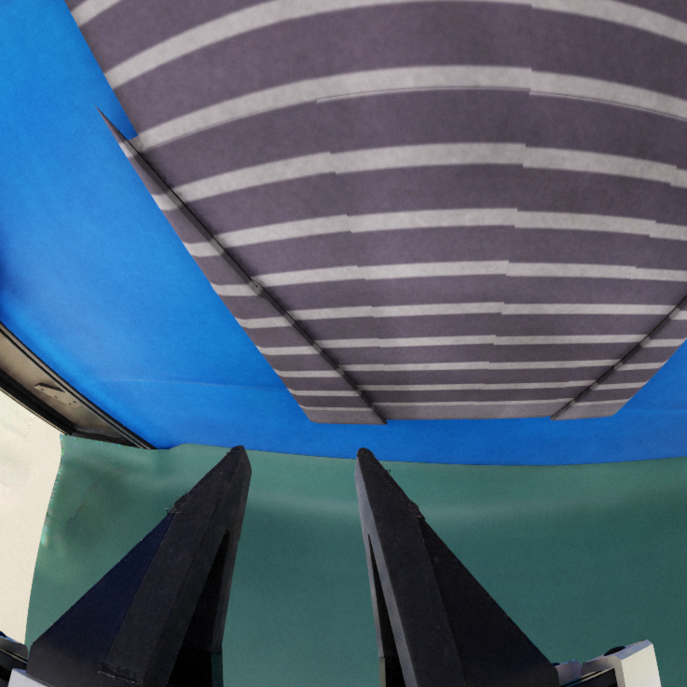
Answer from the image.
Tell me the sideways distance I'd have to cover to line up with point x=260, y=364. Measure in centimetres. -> left 3.4 centimetres
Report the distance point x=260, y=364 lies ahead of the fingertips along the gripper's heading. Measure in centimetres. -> 11.2 centimetres
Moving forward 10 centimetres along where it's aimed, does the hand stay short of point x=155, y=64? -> no
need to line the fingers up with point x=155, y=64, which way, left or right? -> left
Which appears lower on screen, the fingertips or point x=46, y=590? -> point x=46, y=590
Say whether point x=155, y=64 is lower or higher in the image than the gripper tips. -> higher
